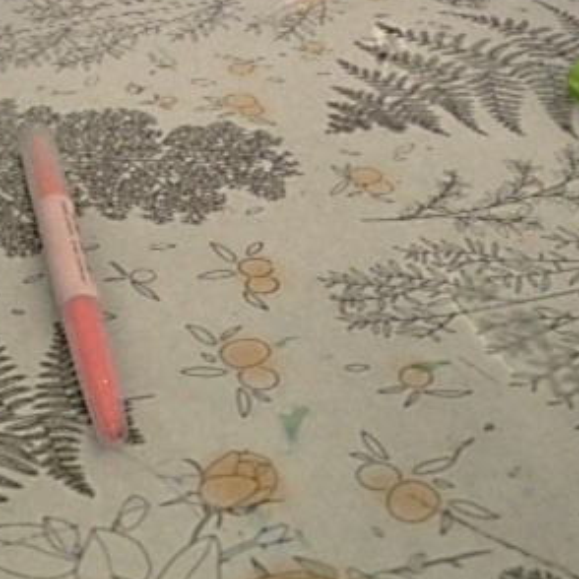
Between point [552, 152] and the pink cylinder @ [48, 180], the one lying at greater depth is point [552, 152].
Point [327, 286] appears at a camera distance of 33 cm.
The front-to-back separation from point [52, 414] back to point [237, 245] is 6 cm.
The scene depth at point [91, 450] is 27 cm.
The distance from the camera to point [42, 205] is 33 cm.
Measured from the camera, point [69, 20] is 45 cm away.
The vector from point [237, 245] to point [91, 450] has a length of 9 cm.
